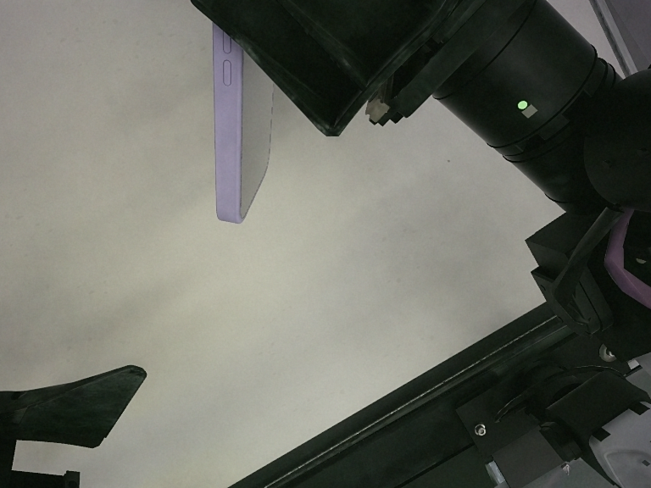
pixel (320, 380) camera range - 563 mm
pixel (458, 306) depth (from camera) - 576 mm
distance camera to pixel (142, 12) - 496 mm
farther target (pixel (94, 205), pixel (527, 135)) - Pixel (94, 205)
